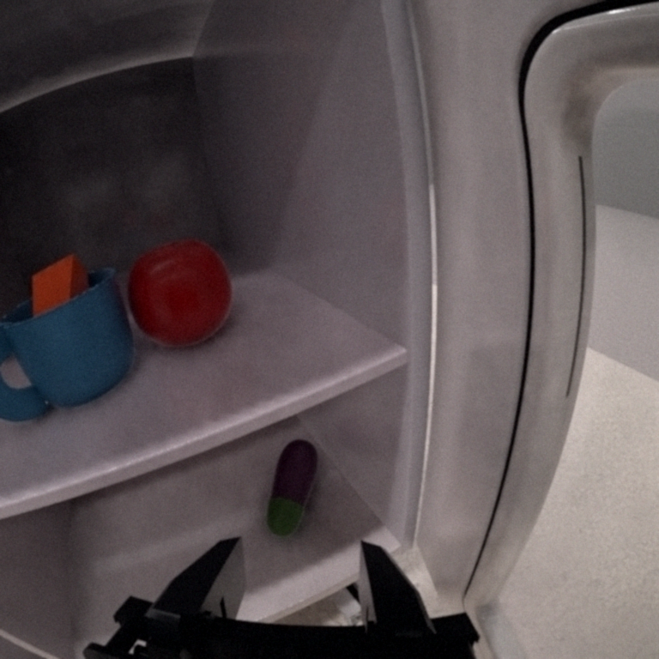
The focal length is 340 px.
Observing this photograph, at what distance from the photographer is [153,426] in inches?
3.62

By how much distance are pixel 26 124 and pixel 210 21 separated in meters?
0.219

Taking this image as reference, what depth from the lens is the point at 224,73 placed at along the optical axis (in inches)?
7.42

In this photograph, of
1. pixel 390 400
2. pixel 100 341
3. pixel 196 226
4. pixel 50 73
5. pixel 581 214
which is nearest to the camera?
pixel 581 214

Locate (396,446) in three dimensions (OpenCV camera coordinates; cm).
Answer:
(3.1, 5.3, 14.6)

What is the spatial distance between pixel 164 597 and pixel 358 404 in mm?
126

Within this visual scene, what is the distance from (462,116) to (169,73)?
0.353m

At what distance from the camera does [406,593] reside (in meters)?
0.071

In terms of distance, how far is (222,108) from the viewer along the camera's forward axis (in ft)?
0.707

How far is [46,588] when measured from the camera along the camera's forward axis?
0.387ft

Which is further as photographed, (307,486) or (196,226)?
(196,226)

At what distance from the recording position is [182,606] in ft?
0.198

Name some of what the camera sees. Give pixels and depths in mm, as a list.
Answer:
- purple toy vegetable (300, 474): 213 mm
- blue cup (55, 341): 87 mm
- red fruit (187, 272): 117 mm

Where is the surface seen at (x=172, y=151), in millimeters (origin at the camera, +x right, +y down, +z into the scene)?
(-165, -188, 297)

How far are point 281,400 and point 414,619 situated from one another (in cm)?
7.2

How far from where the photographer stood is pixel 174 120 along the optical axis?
0.284 meters

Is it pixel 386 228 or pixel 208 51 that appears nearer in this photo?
pixel 386 228

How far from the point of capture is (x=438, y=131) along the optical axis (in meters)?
0.082
